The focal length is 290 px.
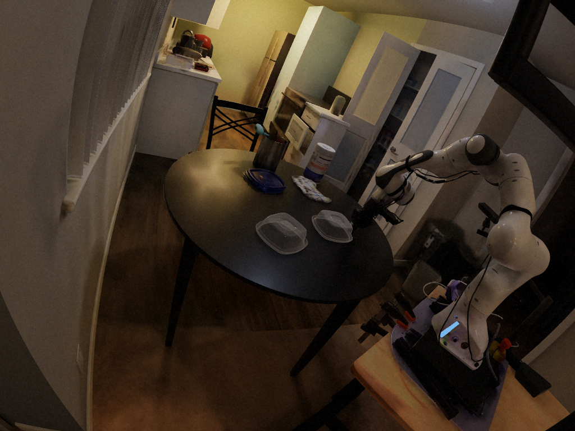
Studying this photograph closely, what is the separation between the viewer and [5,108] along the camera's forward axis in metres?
0.226

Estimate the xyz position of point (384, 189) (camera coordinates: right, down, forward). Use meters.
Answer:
(0.378, -0.099, 1.096)

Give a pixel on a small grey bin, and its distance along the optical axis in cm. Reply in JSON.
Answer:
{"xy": [419, 277], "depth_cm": 235.4}

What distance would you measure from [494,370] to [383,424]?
2.956ft

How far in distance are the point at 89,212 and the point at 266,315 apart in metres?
1.164

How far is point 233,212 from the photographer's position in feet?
3.485

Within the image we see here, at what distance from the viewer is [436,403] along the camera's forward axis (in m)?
0.567

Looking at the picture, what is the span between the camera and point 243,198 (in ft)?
3.841

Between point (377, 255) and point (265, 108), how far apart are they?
148.3 centimetres

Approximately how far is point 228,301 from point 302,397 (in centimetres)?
70.5

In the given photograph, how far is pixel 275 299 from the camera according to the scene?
1848 mm

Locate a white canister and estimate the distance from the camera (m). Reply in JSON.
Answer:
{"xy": [322, 164], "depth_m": 1.534}

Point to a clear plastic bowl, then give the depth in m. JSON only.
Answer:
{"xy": [332, 224], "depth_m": 1.155}

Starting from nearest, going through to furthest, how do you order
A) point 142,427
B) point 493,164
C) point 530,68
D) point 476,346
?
point 530,68 < point 476,346 < point 493,164 < point 142,427

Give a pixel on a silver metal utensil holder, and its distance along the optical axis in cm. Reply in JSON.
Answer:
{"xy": [270, 156], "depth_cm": 142.3}

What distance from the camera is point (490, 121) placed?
2024mm

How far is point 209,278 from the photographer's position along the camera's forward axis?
1.765m

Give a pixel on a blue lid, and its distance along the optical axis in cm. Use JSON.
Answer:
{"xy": [269, 182], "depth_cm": 132.7}

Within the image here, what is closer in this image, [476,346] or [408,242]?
[476,346]

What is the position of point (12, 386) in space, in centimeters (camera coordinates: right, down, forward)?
(-68.3, 42.5, 40.9)

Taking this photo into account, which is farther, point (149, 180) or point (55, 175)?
point (149, 180)

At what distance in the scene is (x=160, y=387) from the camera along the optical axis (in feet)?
3.533

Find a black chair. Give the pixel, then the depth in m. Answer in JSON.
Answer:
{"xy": [215, 103], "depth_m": 1.910}
